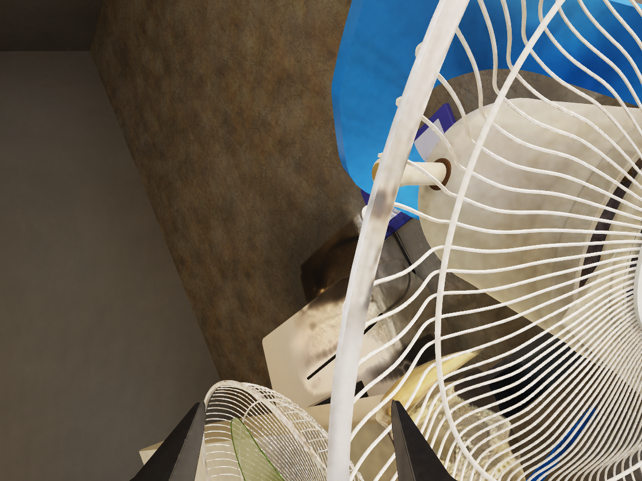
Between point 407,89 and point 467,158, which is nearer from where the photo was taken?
point 407,89

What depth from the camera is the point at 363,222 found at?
0.340 feet

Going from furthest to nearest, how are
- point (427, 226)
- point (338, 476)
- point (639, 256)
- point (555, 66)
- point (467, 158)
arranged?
point (555, 66) > point (427, 226) > point (467, 158) > point (639, 256) > point (338, 476)

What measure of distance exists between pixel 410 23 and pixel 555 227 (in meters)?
0.25

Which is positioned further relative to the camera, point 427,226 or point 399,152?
point 427,226

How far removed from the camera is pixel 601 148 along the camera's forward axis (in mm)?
228

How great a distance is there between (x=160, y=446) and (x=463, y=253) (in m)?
0.21

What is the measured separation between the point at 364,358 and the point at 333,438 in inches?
1.62

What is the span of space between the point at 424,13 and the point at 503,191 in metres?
0.22

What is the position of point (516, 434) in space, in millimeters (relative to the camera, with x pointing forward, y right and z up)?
(238, 84, -83)

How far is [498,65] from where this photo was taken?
46.5 cm

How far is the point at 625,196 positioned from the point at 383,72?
0.26m

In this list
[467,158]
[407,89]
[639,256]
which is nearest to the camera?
[407,89]

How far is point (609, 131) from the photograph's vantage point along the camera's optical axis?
9.19 inches

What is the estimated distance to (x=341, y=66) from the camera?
0.44m

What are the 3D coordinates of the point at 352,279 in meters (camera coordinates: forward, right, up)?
(0.106, 0.006, -0.007)

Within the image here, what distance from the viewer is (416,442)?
11.1 cm

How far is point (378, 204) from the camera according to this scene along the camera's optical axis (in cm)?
10.2

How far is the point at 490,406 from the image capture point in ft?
0.74

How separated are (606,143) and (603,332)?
0.08m

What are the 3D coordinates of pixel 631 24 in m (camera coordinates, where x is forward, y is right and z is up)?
(0.471, 0.260, 0.180)

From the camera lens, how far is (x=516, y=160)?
0.844ft

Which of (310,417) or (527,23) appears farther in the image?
(310,417)
